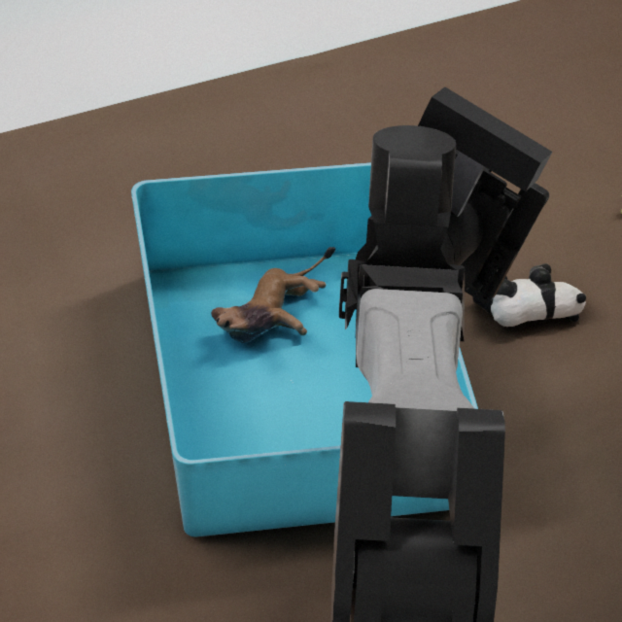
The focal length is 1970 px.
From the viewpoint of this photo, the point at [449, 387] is 1.14 m away.
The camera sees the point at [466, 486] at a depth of 1.09 m.
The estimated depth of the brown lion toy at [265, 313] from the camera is 1.69 m.
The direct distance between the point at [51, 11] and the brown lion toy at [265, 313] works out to 0.51 m.
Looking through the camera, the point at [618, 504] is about 1.62 m away.
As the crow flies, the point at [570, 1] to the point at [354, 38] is 0.24 m.
